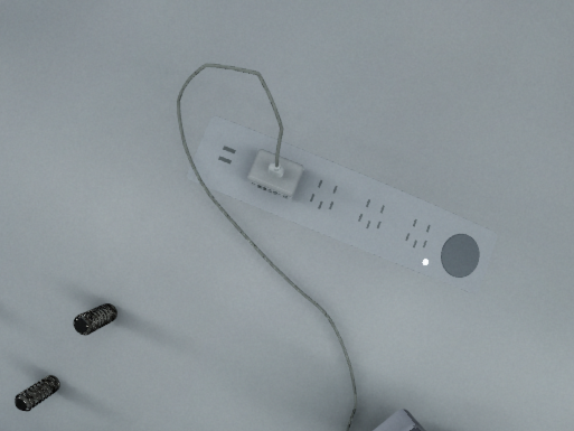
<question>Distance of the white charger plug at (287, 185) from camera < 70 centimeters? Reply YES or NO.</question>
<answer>YES</answer>
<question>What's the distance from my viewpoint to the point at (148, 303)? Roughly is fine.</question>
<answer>33 centimeters</answer>
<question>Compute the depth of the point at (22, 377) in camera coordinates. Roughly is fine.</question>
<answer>32 centimeters</answer>
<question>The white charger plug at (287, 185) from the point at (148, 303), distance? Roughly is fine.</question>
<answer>15 centimeters</answer>
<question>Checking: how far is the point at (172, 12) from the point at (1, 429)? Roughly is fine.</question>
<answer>43 centimeters</answer>
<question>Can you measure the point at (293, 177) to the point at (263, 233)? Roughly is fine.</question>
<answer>6 centimeters</answer>
